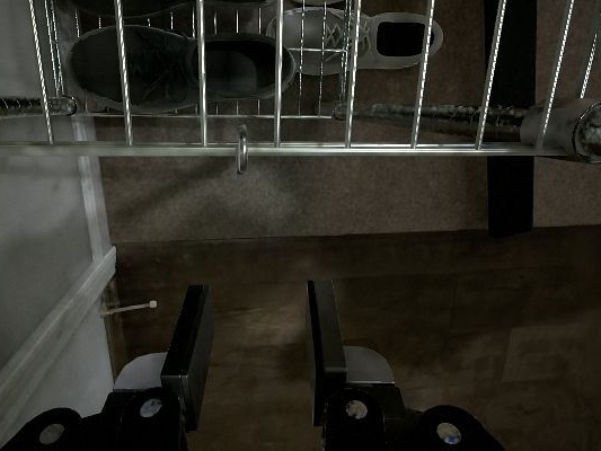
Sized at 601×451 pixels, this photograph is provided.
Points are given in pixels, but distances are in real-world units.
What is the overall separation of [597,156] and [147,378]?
0.200 meters

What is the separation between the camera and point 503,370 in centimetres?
100.5

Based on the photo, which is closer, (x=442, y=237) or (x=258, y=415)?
(x=442, y=237)

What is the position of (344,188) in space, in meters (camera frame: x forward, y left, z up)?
(0.787, -0.085, 0.072)

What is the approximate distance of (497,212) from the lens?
0.796 metres

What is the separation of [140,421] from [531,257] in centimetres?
100.0

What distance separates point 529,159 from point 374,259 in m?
0.344

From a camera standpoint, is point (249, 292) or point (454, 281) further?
point (454, 281)

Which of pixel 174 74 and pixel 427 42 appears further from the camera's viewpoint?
pixel 174 74

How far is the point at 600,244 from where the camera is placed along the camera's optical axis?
939mm

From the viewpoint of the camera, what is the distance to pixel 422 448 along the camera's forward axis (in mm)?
83

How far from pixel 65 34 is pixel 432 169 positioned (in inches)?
26.68

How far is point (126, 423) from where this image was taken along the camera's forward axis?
82mm

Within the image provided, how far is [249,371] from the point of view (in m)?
0.884

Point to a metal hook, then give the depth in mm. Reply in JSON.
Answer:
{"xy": [244, 160], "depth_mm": 161}

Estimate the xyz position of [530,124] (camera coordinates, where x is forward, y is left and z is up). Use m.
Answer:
(0.207, -0.115, 0.051)

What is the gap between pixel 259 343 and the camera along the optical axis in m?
0.867

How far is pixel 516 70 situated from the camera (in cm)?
71.4
